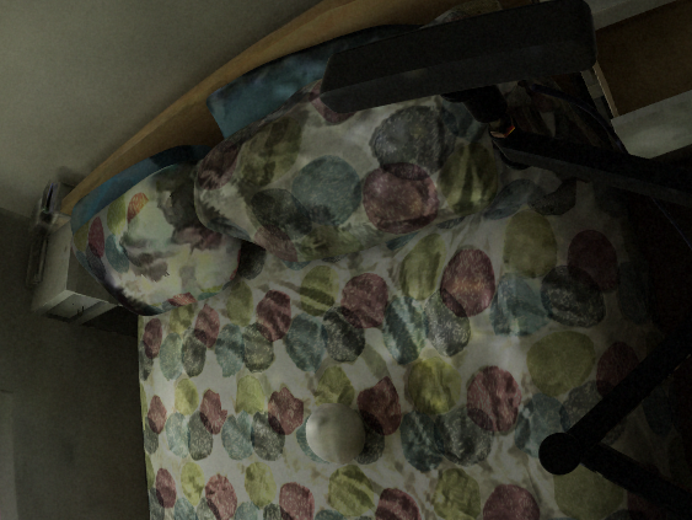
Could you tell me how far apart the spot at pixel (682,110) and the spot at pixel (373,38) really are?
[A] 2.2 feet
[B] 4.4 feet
[A] 2.2 feet
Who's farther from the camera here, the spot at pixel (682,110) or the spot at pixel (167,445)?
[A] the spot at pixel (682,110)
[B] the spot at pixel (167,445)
[B] the spot at pixel (167,445)
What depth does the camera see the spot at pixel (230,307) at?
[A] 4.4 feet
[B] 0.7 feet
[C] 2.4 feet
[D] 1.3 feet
[A] 4.4 feet
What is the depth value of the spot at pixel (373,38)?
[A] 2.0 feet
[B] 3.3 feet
[B] 3.3 feet
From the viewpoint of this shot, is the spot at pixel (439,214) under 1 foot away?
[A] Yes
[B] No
[B] No
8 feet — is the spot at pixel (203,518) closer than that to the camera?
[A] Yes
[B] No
[A] Yes
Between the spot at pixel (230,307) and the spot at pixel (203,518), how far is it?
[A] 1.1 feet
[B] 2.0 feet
[B] 2.0 feet
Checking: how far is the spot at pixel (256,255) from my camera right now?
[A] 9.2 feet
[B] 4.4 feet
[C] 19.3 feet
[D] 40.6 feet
[B] 4.4 feet
